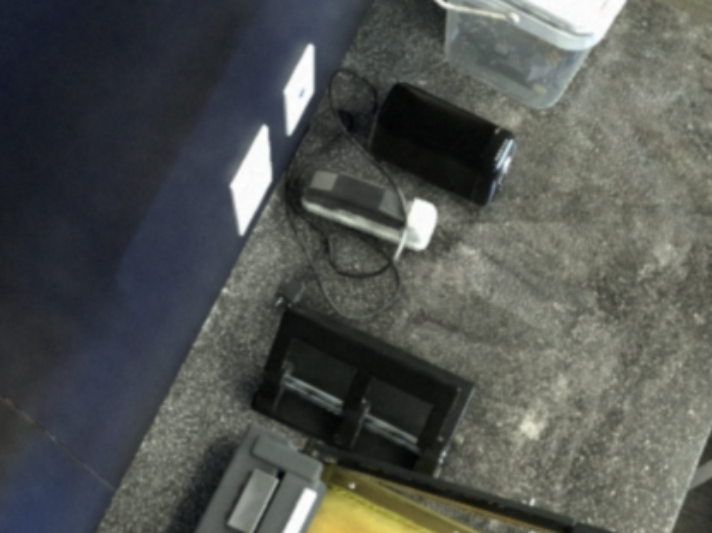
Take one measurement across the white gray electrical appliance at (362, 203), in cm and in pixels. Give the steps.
True span ≈ 12.9 cm
Edges: (306, 182), (403, 219)
Apparent span = √((403 - 306)² + (219 - 182)²) = 104 px
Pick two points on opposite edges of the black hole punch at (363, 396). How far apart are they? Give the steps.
True span ≈ 25.2 cm
Edges: (270, 352), (460, 443)
Apparent span = √((460 - 270)² + (443 - 352)²) = 211 px
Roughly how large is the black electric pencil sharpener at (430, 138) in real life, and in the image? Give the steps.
True span ≈ 17.5 cm
Edges: (376, 113), (507, 174)
Apparent span = √((507 - 376)² + (174 - 113)²) = 145 px
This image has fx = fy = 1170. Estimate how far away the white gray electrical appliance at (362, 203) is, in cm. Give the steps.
Distance = focal length × true span / apparent span = 1170 × 12.9 / 104 = 145.1 cm
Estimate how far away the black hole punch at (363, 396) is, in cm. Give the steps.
Distance = focal length × true span / apparent span = 1170 × 25.2 / 211 = 139.7 cm
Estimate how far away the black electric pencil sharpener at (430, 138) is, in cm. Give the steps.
Distance = focal length × true span / apparent span = 1170 × 17.5 / 145 = 141.2 cm
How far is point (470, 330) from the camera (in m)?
1.449
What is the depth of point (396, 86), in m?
1.429
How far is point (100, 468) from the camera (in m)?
1.275
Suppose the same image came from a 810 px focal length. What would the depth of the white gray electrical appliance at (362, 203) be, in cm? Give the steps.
Distance = focal length × true span / apparent span = 810 × 12.9 / 104 = 100.5 cm
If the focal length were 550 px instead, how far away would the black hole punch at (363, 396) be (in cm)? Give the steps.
Distance = focal length × true span / apparent span = 550 × 25.2 / 211 = 65.7 cm
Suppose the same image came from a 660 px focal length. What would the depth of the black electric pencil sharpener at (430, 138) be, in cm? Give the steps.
Distance = focal length × true span / apparent span = 660 × 17.5 / 145 = 79.7 cm
